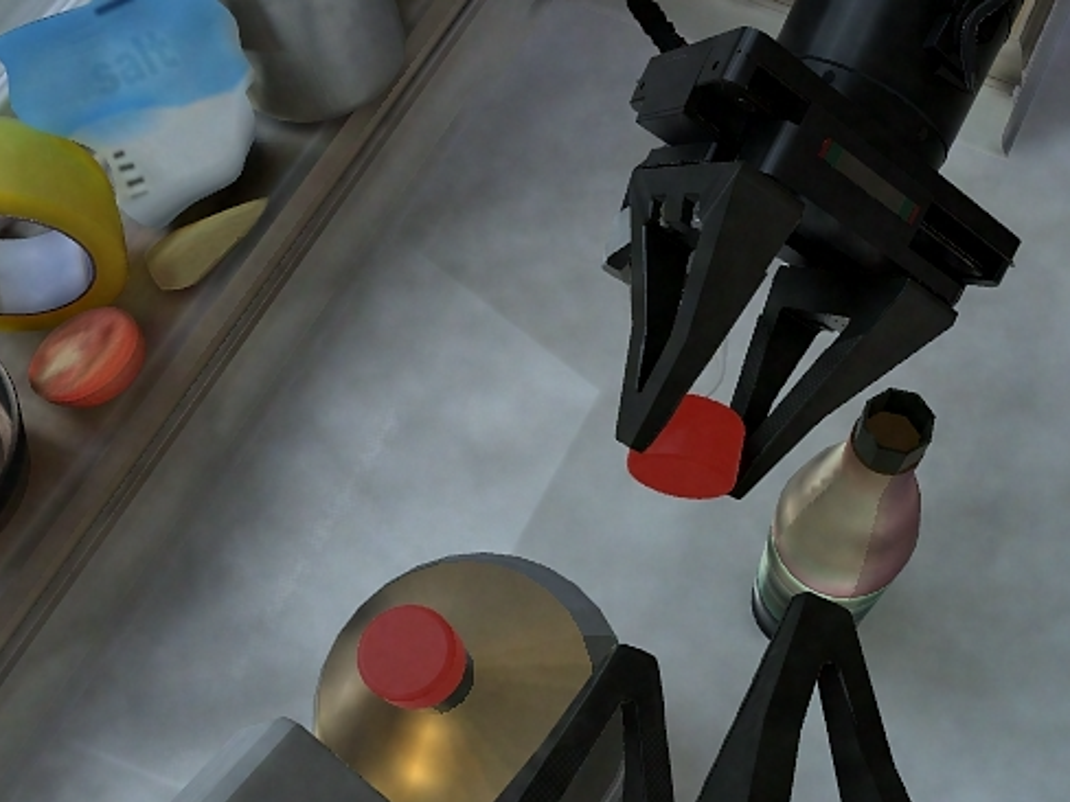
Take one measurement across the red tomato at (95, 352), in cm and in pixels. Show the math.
Actual size ≈ 6.2 cm
Edge pixels: (48, 400), (131, 317)
Size in the image = sqrt((131 - 48)^2 + (400 - 317)^2) = 117 px
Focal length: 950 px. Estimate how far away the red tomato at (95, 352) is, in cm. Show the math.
Distance from the camera = focal length * actual size / size in the image = 950 * 6.2 / 117 = 50.3 cm
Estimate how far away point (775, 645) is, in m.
0.198
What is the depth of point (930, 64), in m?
0.240
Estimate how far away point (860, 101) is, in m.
0.239
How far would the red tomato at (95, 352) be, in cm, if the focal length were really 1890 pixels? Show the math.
Distance from the camera = focal length * actual size / size in the image = 1890 * 6.2 / 117 = 100.2 cm
